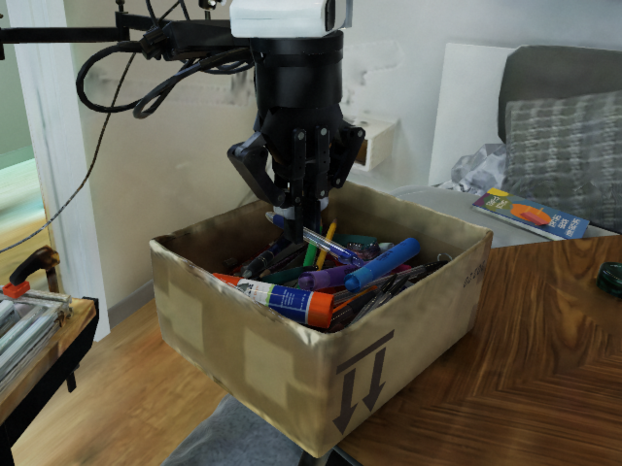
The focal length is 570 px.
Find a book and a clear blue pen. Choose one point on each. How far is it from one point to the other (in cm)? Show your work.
Book: pixel (516, 204), depth ≈ 136.2 cm
Clear blue pen: pixel (334, 250), depth ≈ 48.6 cm
Difference in the image plane ≈ 47.6 cm
Depth difference = 136.2 - 48.6 = 87.6 cm
Total distance = √(difference in the image plane² + depth difference²) = √(47.6² + 87.6²) = 99.7 cm
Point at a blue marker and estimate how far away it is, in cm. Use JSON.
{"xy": [383, 264], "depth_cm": 52.1}
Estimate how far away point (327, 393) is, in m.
0.391
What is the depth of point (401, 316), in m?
0.428
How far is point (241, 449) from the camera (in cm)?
100.5
